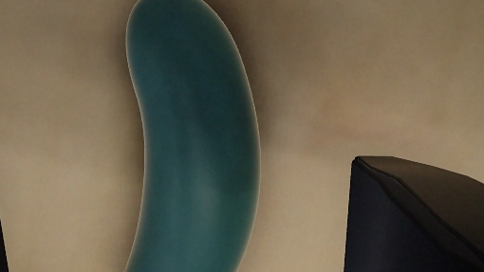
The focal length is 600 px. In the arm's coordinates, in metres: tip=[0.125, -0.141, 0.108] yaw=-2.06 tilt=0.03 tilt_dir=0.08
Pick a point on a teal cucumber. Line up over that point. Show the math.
Teal cucumber: pixel (179, 227)
Spot straight below the gripper: (192, 179)
Error right in the picture ≈ -0.003 m
Error up in the picture ≈ -0.009 m
Picture right, in the arm's axes = (cos(yaw), sin(yaw)) = (cos(-2.06), sin(-2.06)) = (-0.470, -0.883)
Picture up, in the arm's axes = (-sin(yaw), cos(yaw)) = (0.883, -0.470)
Move = error right × picture right + error up × picture up = -0.003 × (-0.470, -0.883) + (-0.009) × (0.883, -0.470) = (-0.007, 0.007) m
New position = tip + move = (0.125, -0.141) + (-0.007, 0.007) = (0.118, -0.134) m
Distance to move = √((-0.007)² + 0.007²) = 0.010 m
Already lined up (within 0.02 m)? 0.010 < 0.02, so yes
